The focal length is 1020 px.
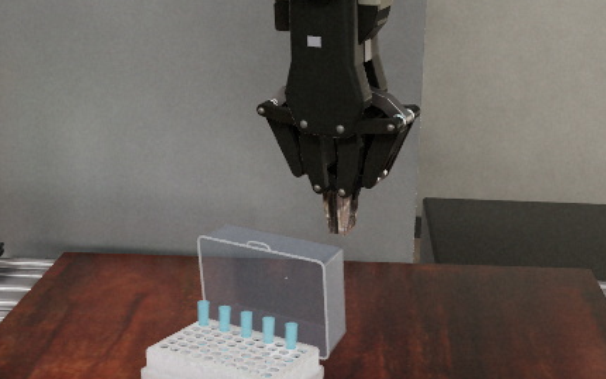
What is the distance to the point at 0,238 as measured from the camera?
119.3cm

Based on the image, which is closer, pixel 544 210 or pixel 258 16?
pixel 258 16

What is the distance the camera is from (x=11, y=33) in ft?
3.706

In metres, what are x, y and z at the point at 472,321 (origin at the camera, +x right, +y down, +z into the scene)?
(0.169, 0.131, 1.011)

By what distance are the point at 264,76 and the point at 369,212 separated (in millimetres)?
196

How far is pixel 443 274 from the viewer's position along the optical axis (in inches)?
45.05

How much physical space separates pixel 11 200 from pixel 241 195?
0.870 feet

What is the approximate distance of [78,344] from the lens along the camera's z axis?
36.97 inches

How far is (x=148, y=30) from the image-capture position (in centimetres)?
112.4

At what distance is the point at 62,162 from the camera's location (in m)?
1.167

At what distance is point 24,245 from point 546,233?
2.459 ft

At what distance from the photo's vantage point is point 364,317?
1.015 m

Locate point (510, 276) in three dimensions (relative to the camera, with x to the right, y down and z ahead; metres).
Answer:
(0.233, 0.098, 1.140)

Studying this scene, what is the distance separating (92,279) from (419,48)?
17.14 inches

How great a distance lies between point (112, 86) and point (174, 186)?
132 millimetres

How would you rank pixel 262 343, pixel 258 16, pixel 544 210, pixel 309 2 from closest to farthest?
pixel 309 2 → pixel 262 343 → pixel 258 16 → pixel 544 210

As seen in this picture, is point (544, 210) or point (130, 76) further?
point (544, 210)

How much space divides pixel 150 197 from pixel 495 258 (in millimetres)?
493

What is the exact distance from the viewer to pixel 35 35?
113.0 centimetres

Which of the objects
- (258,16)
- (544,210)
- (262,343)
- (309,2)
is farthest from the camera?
(544,210)

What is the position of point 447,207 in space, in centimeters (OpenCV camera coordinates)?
(23.0, 2.9, 162.2)

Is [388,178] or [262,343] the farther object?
[388,178]

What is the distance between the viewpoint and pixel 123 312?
1.017m
